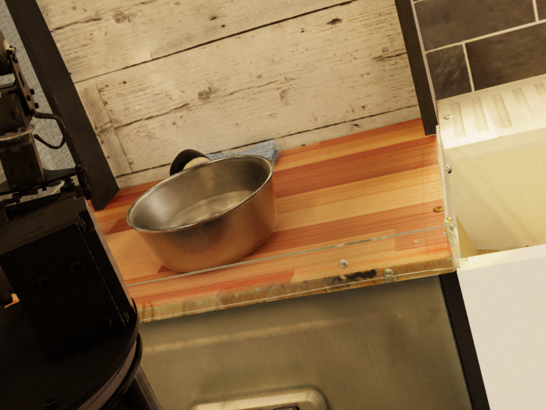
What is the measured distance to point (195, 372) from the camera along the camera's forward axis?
52.8 cm

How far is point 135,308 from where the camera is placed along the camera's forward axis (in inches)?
10.56

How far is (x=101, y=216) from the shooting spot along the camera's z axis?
675 mm

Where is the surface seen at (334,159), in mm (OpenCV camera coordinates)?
(54, -40, 618)

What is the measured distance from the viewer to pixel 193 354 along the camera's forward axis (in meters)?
0.52

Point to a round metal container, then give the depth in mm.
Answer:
[182,231], 481 mm

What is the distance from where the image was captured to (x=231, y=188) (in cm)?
57.9

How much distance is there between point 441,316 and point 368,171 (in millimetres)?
149

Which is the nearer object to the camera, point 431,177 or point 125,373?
point 125,373

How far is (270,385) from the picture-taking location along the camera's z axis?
1.710ft

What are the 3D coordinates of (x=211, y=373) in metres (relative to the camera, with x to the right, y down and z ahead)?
(-0.047, 0.127, 0.526)

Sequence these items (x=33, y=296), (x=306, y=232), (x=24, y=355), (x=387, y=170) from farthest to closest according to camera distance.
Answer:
(x=387, y=170) → (x=306, y=232) → (x=24, y=355) → (x=33, y=296)

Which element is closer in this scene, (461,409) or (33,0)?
(461,409)

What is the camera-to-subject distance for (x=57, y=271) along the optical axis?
23.9 cm

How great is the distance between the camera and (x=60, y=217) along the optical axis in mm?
244

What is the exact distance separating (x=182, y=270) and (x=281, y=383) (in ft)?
0.37

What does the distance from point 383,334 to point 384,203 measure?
0.10 m

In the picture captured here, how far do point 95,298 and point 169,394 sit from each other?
1.044 feet
